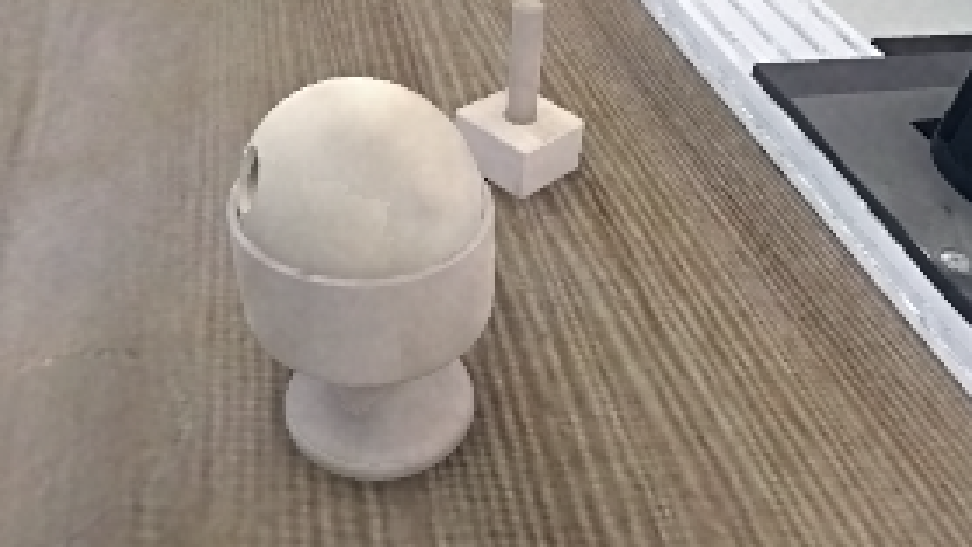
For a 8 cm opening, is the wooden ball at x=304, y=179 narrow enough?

yep

